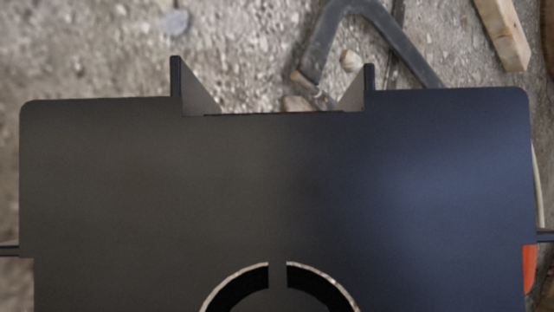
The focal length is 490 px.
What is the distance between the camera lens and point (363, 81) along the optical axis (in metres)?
0.06

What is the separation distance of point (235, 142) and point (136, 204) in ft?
0.05

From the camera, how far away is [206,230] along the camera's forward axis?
6.0cm

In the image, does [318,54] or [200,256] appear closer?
[200,256]

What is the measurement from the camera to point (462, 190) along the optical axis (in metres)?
0.06

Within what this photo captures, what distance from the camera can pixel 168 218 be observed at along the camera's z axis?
0.197ft

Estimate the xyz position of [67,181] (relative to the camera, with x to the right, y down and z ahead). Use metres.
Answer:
(-0.026, 0.003, 0.061)

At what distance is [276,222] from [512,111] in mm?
33

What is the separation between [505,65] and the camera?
0.52 meters

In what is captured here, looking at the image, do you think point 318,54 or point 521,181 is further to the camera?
point 318,54

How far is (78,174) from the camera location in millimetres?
61

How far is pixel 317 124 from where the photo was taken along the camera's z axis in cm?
6.1

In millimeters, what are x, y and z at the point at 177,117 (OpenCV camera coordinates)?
(-13, -5, 61)

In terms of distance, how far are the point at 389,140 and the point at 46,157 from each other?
43 mm

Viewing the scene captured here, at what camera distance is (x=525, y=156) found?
6.0 centimetres

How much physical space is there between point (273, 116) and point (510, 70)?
0.54 metres

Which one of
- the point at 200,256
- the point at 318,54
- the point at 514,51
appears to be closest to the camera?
the point at 200,256
